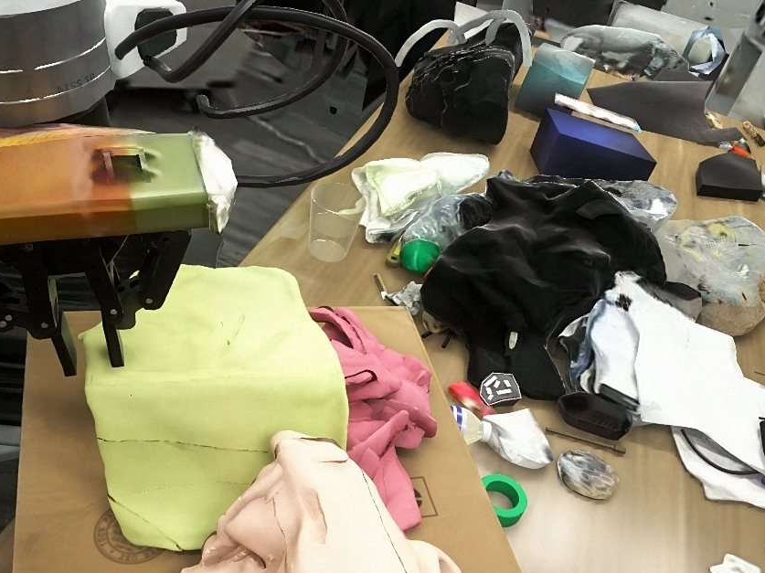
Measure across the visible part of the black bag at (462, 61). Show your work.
Actual size ~ 27.5 cm
Endpoints: (437, 127), (481, 16)
Size in the image = sqrt((481 - 437)**2 + (127 - 16)**2) = 119 px
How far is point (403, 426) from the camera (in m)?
0.600
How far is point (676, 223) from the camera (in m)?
1.576
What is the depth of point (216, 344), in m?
0.518
